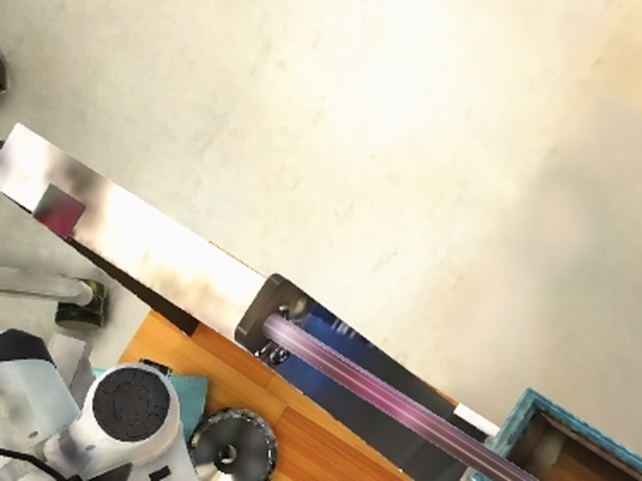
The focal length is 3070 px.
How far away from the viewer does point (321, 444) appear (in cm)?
303.0

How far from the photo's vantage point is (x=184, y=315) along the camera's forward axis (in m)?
3.092

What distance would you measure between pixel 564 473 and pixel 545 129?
0.937 meters

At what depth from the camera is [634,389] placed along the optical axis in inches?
139.10

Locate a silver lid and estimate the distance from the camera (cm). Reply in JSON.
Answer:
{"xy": [231, 449], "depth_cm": 304.6}

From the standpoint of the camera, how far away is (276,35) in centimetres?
386.2

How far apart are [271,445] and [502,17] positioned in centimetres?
88.5

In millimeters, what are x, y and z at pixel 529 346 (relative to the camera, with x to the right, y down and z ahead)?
(245, 125, 3601)

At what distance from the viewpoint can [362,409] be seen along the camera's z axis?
2.733 m

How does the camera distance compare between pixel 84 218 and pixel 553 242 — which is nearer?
pixel 84 218

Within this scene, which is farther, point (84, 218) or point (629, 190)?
point (629, 190)

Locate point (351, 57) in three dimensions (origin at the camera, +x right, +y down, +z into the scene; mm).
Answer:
(38, -227, 3810)

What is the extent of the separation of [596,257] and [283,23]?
21.33 inches

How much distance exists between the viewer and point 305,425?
3043 millimetres

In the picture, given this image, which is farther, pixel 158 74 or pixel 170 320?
pixel 158 74

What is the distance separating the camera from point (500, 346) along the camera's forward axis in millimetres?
3616

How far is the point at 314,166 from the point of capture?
12.421 ft

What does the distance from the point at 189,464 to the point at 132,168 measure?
1056 mm
